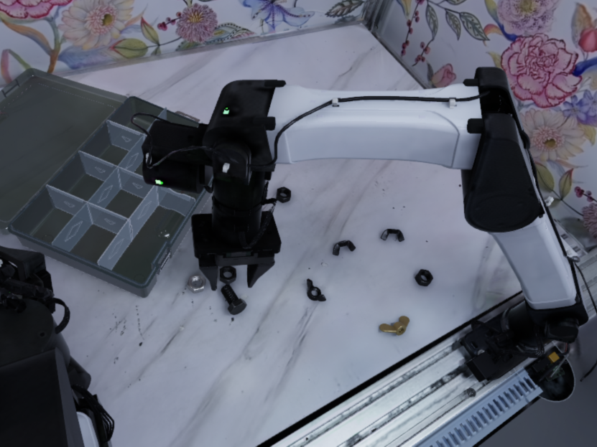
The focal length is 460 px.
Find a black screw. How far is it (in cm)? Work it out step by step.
Position in the image: (230, 296)
Edges: (221, 289), (242, 311)
Size in the image = √((242 - 221)² + (311 - 289)²) = 30 px
True size ≈ 4.2 cm
Depth = focal length × true size / size in the image = 460 × 4.2 / 30 = 64.4 cm
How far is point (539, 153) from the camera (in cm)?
90.8
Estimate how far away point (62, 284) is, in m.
0.611
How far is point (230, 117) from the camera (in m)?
0.409
